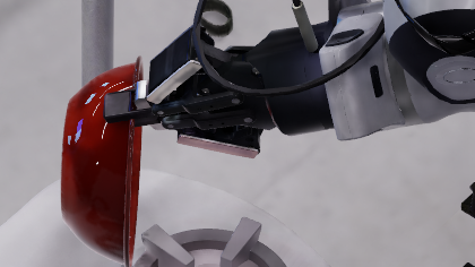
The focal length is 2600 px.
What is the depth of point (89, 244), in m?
1.884
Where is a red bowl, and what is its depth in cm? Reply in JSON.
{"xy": [104, 146], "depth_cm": 184.0}
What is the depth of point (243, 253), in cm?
203.7
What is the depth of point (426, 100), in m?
1.739
